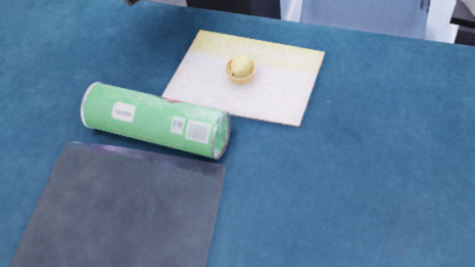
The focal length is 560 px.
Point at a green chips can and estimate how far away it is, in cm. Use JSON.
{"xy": [185, 130], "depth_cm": 73.6}
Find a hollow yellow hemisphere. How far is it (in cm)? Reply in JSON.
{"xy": [234, 80], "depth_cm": 82.9}
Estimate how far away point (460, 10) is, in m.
0.894
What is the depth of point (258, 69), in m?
0.863
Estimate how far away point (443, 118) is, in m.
0.786
